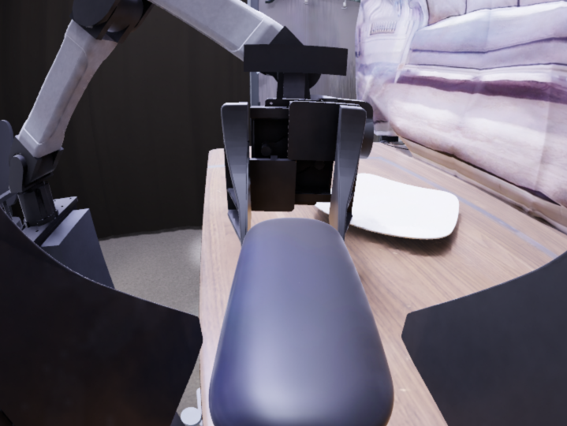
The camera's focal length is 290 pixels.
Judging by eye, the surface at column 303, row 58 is 8.9 inches from the camera.
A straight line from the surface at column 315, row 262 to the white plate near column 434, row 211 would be 13.8 inches long.
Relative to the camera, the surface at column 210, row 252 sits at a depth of 13.2 inches.
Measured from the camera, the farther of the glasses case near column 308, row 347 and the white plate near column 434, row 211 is the white plate.
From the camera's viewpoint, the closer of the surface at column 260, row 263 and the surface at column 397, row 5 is the surface at column 260, row 263.
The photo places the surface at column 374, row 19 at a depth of 34.8 inches.
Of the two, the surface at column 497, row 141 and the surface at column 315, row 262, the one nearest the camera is the surface at column 315, row 262.
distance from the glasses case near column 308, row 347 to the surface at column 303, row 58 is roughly 8.8 inches
